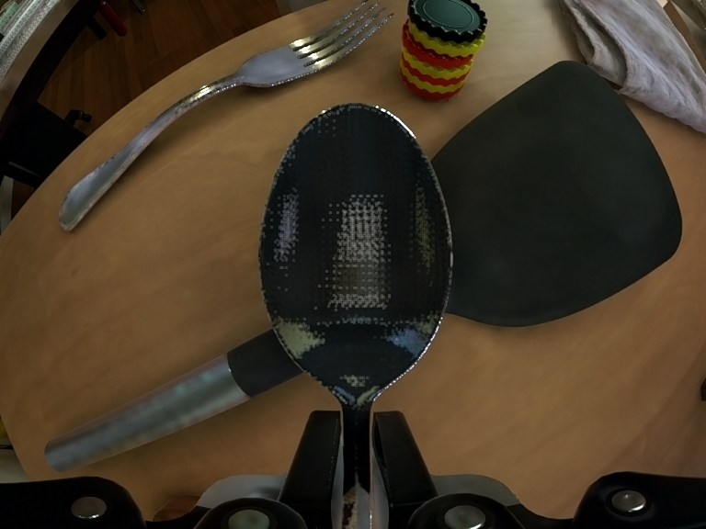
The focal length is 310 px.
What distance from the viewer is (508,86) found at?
131 mm

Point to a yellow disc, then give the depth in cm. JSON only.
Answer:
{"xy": [447, 89], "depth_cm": 12.0}

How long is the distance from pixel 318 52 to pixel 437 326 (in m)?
0.14

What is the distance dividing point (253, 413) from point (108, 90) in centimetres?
165.3

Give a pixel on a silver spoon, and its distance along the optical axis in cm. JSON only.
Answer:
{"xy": [344, 252], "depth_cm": 6.9}

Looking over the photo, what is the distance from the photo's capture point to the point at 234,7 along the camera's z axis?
1016mm

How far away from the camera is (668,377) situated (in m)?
0.11

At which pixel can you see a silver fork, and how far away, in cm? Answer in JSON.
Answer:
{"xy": [263, 75], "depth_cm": 12.6}

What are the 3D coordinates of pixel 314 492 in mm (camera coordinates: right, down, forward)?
(-5, 30, 33)

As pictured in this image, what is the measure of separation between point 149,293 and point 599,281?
18.9 centimetres

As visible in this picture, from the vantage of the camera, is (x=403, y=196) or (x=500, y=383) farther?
(x=500, y=383)

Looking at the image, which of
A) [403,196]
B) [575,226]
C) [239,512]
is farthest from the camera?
[575,226]

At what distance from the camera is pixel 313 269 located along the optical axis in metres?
0.07

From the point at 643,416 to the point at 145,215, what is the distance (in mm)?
290

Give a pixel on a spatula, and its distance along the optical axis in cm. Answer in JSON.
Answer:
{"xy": [561, 243], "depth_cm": 9.8}

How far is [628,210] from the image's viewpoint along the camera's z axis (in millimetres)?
85

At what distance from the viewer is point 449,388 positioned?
11.5cm

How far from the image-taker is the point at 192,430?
114 millimetres

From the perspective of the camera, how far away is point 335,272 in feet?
0.23

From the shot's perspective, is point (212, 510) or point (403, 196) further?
point (403, 196)

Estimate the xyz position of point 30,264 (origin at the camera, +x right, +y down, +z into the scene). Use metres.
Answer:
(-0.207, 0.000, 0.124)
